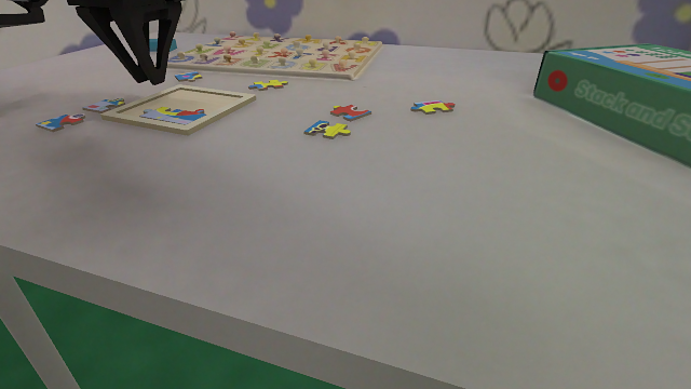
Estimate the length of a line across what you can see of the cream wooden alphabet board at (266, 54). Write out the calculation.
Real span ≈ 28.6 cm
Endpoints: (186, 51), (371, 59)
Span in pixels = √((371 − 186)² + (59 − 51)²) = 185 px
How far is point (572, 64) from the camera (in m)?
0.376
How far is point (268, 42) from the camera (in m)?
0.624
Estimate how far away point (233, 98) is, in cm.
42.4
